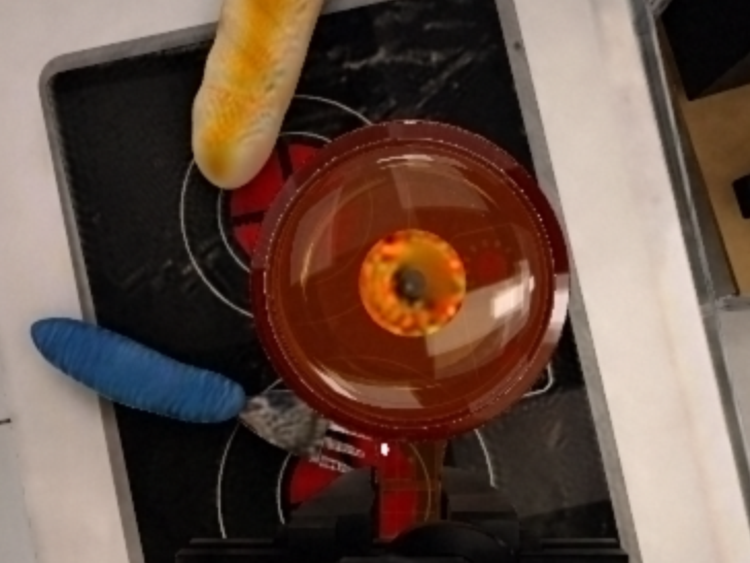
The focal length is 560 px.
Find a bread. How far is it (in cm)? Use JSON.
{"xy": [233, 126], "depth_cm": 20.1}
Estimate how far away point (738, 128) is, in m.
0.83
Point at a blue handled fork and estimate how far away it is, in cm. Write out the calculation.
Pixel: (180, 392)
Edge pixels: (188, 420), (205, 369)
Span in pixels = sqrt((205 - 188)^2 + (420 - 369)^2) = 54 px
Actual span ≈ 1.9 cm
Distance = focal length * actual span / span in pixels = 560 * 1.9 / 54 = 19.7 cm
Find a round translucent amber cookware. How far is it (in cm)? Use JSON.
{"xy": [417, 308], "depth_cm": 13.3}
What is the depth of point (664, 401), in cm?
22.5
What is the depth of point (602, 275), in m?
0.23
